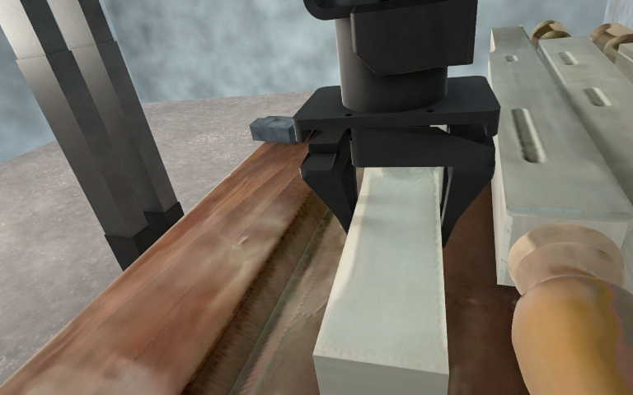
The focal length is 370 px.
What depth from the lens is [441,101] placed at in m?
0.188

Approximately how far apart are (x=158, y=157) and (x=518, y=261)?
0.731 meters

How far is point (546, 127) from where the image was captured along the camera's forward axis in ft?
1.077

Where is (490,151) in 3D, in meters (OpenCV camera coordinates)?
(0.083, -0.022, 0.177)

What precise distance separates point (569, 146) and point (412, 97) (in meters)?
0.190

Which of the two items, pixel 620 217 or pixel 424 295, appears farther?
pixel 620 217

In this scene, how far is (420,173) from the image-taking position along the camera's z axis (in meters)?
0.276

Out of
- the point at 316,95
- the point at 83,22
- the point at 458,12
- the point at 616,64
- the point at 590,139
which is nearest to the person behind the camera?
the point at 458,12

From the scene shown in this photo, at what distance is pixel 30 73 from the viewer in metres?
0.601

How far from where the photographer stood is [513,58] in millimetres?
546

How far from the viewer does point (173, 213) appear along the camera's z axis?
0.830 m

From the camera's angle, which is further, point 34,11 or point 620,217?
point 34,11

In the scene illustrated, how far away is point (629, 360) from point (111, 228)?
0.802 meters

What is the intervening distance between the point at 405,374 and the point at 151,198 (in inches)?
30.10

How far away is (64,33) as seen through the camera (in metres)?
0.659

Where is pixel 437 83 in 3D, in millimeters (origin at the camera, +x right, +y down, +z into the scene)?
(60, -56, 183)

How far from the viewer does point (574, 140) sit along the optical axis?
0.299 meters
